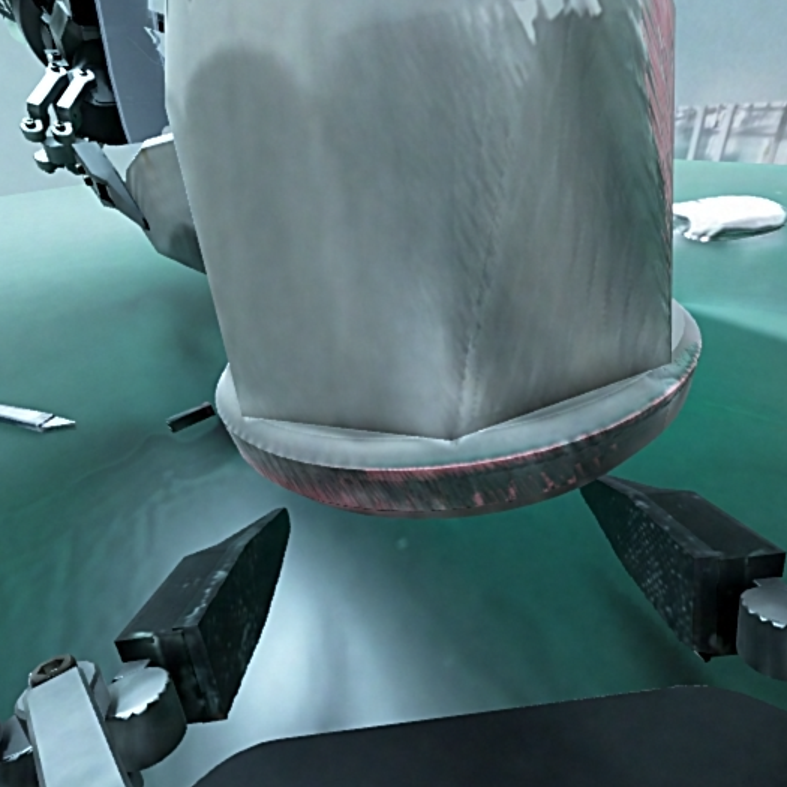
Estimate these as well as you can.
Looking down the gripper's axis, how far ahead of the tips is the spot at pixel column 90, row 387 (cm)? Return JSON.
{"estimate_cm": 16.8}

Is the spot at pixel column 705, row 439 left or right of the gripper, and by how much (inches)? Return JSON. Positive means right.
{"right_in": 5.0}

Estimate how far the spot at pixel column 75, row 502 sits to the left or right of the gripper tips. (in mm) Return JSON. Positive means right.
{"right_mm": -156}

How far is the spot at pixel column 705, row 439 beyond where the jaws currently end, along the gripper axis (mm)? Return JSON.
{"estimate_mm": 56}

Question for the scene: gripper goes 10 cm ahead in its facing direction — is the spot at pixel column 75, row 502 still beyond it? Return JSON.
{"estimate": false}

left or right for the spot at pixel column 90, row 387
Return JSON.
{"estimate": "left"}

